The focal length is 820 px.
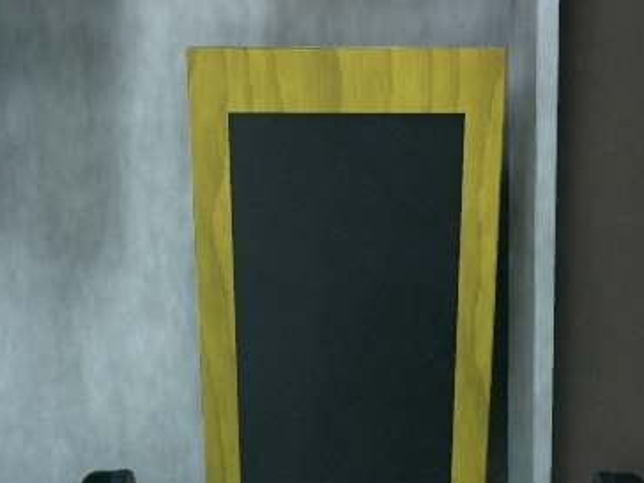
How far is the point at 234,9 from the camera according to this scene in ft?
0.43

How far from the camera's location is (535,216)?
0.12 m

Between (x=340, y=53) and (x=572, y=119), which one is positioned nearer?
(x=340, y=53)

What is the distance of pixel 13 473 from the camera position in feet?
0.50

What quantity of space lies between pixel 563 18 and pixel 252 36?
52mm

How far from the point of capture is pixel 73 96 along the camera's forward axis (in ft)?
0.45

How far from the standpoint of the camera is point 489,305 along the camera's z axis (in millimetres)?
109

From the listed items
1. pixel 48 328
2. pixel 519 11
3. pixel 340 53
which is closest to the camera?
pixel 340 53

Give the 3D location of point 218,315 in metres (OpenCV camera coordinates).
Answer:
(-0.014, 0.010, 0.111)

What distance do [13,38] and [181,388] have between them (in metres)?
0.07

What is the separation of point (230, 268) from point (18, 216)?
0.171ft

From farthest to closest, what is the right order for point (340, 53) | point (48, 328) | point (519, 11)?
point (48, 328)
point (519, 11)
point (340, 53)

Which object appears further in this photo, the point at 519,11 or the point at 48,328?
the point at 48,328

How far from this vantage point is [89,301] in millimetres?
145

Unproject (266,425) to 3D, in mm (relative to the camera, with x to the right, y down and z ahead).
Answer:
(-8, 26, 114)

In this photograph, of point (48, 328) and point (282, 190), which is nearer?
point (282, 190)

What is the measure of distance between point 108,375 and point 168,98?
0.05 m

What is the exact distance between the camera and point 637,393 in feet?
0.49

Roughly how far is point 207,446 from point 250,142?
43 mm

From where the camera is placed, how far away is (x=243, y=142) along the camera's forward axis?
0.10m

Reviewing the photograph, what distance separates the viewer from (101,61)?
0.443ft

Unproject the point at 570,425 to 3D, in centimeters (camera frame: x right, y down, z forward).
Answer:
(4.7, 3.5, 15.2)

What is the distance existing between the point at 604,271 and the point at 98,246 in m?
0.09
